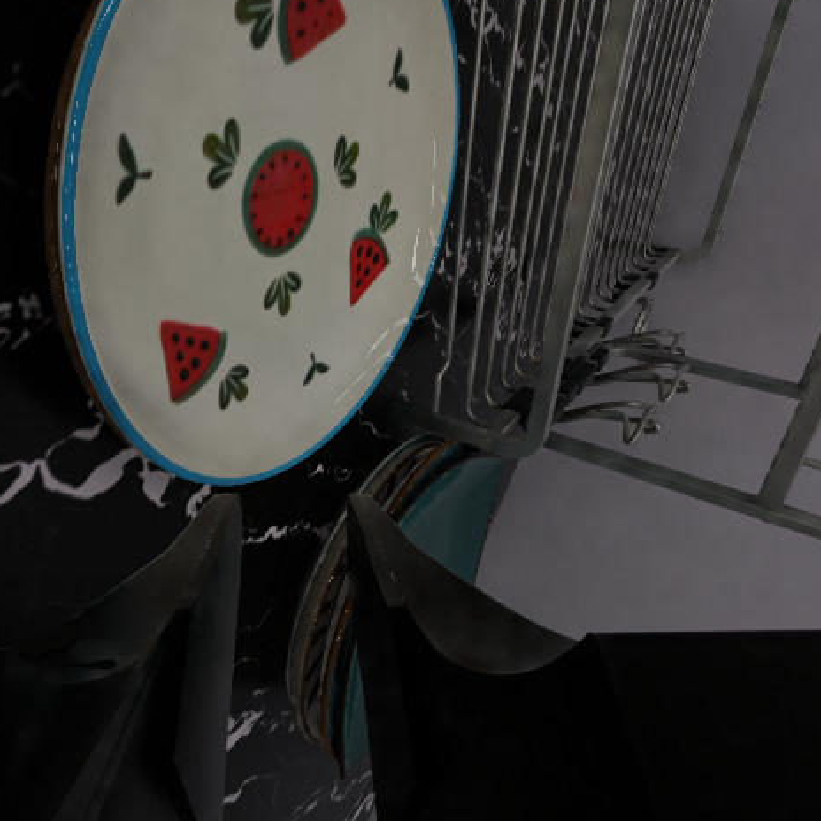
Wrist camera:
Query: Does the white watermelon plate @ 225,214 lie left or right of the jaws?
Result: left
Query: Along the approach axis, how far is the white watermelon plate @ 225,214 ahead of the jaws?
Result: approx. 4.8 inches
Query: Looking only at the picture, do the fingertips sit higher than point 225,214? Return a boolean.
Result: false
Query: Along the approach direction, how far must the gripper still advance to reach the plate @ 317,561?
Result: approx. 3.7 inches
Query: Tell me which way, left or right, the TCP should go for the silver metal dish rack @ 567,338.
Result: right
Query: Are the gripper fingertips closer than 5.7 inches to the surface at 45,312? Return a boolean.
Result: true
